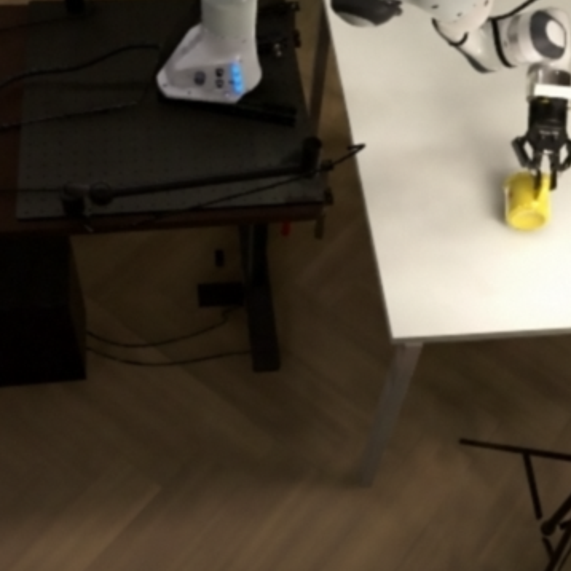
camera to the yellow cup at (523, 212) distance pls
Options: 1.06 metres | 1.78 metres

1.78 metres

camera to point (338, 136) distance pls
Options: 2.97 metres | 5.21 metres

2.97 metres

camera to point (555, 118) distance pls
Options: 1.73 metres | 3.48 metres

1.73 metres

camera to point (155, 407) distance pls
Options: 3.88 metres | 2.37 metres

2.37 metres

